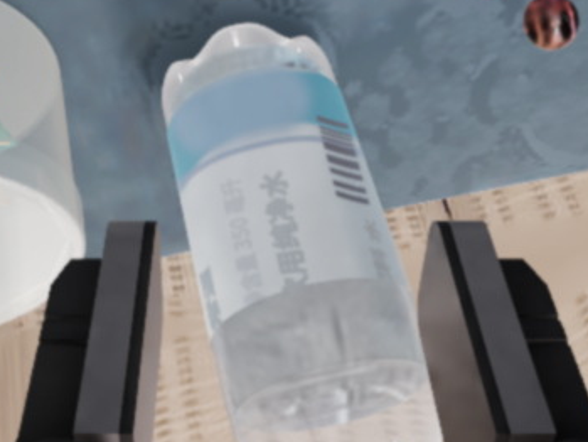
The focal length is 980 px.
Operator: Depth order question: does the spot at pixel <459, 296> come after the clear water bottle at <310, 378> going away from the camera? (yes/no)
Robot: No
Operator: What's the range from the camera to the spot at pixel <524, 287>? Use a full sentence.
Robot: The depth of the spot at pixel <524, 287> is 13.4 cm.
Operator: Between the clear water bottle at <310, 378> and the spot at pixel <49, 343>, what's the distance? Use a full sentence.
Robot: The Euclidean distance from the clear water bottle at <310, 378> to the spot at pixel <49, 343> measures 11.7 cm.
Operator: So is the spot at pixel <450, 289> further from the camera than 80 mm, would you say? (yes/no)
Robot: Yes
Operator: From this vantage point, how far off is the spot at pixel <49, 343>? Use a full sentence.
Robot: The distance between the lens and the spot at pixel <49, 343> is 12.3 cm.
